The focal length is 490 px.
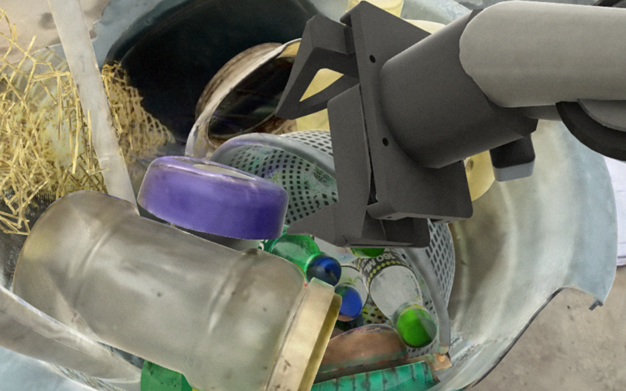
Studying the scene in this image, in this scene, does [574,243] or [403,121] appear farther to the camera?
[574,243]

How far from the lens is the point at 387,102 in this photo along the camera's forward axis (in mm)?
211

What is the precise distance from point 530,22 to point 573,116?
34 mm

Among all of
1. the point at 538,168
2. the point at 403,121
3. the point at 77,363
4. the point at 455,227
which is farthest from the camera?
the point at 455,227

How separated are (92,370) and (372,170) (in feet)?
0.68

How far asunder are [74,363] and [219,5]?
37.3 cm

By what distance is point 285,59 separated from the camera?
57.7cm

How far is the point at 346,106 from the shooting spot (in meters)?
0.22

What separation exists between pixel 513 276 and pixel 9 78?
1.437ft

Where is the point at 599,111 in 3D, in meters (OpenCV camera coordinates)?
(0.086, -0.025, 0.146)

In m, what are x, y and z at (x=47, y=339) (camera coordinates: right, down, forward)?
(-0.120, 0.065, 0.222)

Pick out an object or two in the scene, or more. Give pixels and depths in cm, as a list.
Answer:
- grey strip (76, 23): 32.4 cm
- purple lid (232, 194): 30.7 cm

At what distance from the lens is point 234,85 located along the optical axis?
0.44 metres

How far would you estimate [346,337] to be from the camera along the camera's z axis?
37.2 centimetres

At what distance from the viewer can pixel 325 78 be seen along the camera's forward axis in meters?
0.43

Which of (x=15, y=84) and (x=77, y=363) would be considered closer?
(x=77, y=363)

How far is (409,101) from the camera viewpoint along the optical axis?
0.20 metres

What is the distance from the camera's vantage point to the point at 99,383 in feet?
1.11
